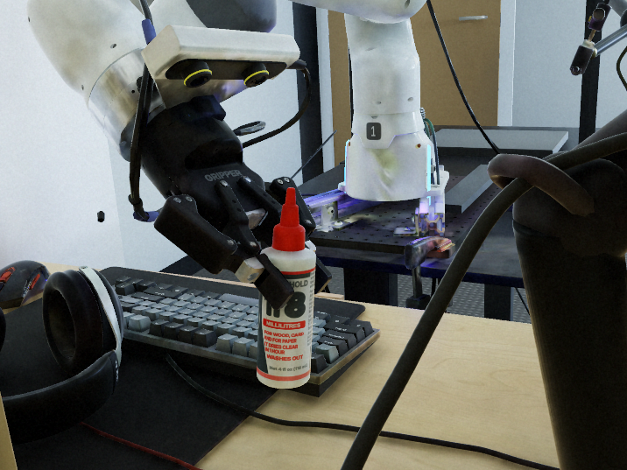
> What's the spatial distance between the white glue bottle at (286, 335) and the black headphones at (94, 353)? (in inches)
9.7
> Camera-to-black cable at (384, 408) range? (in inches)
8.9
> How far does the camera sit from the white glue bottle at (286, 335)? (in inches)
20.4
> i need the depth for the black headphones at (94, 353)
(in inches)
26.5
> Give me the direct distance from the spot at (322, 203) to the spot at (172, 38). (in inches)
28.9
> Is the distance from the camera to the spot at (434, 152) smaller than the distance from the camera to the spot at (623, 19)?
no
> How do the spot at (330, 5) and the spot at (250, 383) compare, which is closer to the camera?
spot at (250, 383)
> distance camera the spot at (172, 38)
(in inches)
18.8
